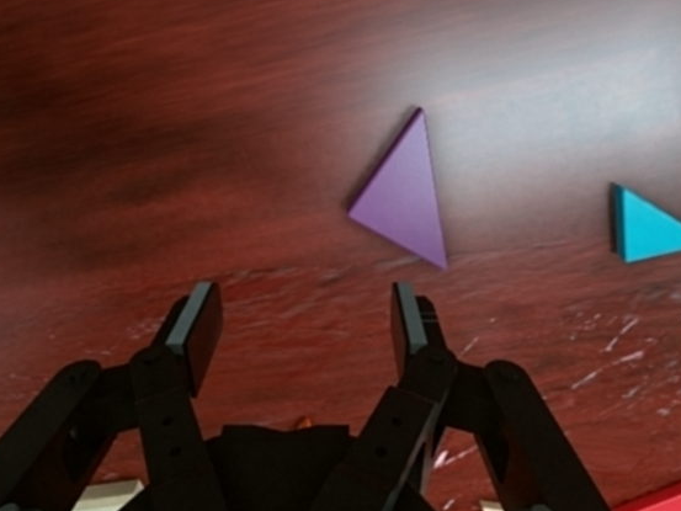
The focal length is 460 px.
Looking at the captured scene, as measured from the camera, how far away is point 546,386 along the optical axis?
322 mm

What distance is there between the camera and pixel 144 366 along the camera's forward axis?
0.132 meters

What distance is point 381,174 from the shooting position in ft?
0.765

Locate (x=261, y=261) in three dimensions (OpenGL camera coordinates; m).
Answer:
(-0.046, -0.003, -0.270)

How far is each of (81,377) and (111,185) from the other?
0.146 metres

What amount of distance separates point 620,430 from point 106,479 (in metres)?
0.383

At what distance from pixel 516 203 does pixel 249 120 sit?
0.495 ft

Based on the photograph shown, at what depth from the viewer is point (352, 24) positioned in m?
0.205

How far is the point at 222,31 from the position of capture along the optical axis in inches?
8.12

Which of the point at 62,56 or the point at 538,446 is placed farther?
the point at 62,56

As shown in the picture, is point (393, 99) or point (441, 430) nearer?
point (441, 430)

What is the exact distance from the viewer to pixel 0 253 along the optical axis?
0.264m

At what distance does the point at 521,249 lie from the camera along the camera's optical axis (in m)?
0.268

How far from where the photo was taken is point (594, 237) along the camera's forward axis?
0.264 m

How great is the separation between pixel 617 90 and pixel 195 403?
0.317 m

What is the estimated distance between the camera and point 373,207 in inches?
9.55

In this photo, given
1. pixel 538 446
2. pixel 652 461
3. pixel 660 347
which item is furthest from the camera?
pixel 652 461

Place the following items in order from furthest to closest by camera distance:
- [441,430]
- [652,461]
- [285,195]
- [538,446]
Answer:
[652,461] > [285,195] > [441,430] > [538,446]

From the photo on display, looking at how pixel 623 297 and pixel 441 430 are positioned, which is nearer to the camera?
pixel 441 430

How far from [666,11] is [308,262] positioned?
0.216 meters

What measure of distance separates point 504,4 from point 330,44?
0.082 meters

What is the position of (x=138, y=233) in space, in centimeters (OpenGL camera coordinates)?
(-11.4, 1.3, -25.9)

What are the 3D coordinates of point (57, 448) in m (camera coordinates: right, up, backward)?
(-0.068, -0.045, -0.114)
